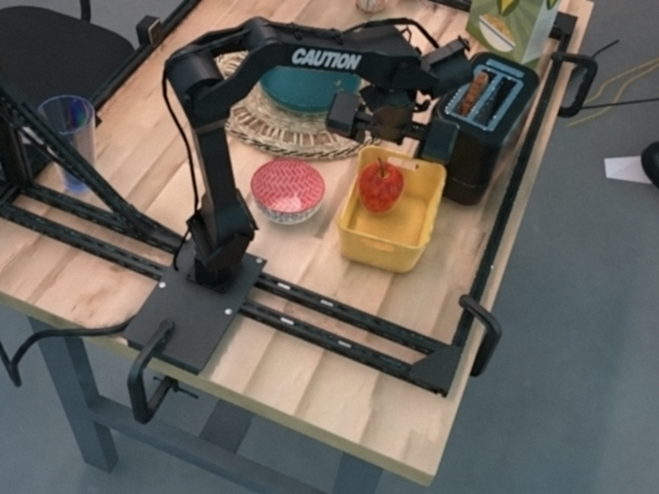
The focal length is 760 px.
| closer to camera (the red apple at (377, 188) vs the point at (635, 310)) | the red apple at (377, 188) |
| the point at (599, 342) z distance from camera | 2.12m |
| closer to camera (the point at (637, 223) vs the point at (33, 216)) | the point at (33, 216) |
| distance the red apple at (377, 188) to the point at (480, 317) | 0.26m |
